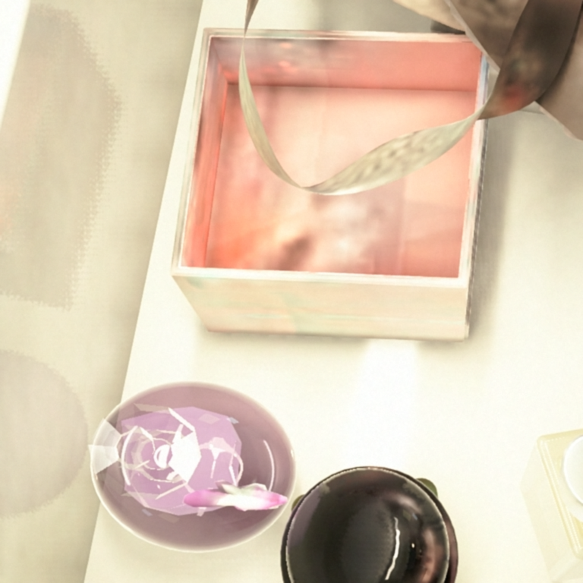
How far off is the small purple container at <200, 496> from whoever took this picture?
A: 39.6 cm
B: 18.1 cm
A
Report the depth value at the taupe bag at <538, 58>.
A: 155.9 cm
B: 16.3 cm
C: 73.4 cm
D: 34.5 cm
D
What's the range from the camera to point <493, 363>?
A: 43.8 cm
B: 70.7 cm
A
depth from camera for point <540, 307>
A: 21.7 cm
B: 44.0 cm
B
